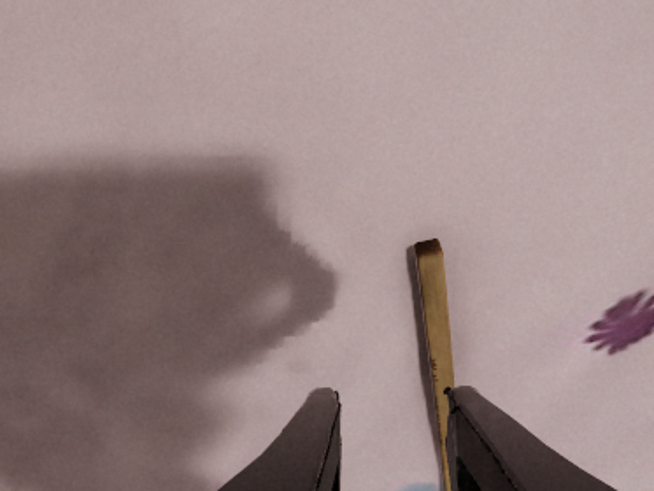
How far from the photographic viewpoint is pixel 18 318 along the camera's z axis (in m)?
0.141

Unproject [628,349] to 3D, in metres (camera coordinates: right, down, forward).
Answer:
(0.101, 0.035, 0.177)

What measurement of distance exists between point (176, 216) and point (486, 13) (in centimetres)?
7.8

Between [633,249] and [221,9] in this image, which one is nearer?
[221,9]

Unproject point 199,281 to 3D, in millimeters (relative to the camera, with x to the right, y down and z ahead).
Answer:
(-32, 9, 141)

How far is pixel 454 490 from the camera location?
94 millimetres

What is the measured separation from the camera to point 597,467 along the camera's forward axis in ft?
0.724

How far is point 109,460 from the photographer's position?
0.176m

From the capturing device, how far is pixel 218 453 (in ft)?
0.602

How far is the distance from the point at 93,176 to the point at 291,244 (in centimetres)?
4.6

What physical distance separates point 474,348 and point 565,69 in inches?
3.38

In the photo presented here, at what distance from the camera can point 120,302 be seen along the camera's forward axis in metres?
0.140

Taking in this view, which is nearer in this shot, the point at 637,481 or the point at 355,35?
the point at 355,35

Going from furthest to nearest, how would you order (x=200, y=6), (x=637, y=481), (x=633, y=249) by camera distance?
(x=637, y=481)
(x=633, y=249)
(x=200, y=6)

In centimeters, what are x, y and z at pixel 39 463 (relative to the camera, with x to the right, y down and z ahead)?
(-9.0, 6.9, 17.5)

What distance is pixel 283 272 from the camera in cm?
14.2

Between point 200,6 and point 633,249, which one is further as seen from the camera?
point 633,249

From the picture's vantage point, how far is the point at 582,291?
159 mm

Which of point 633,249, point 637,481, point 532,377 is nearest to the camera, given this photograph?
point 633,249

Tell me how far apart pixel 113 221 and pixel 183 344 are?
0.041 metres

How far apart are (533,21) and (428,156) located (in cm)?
3.4

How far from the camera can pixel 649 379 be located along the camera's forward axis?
0.189 meters
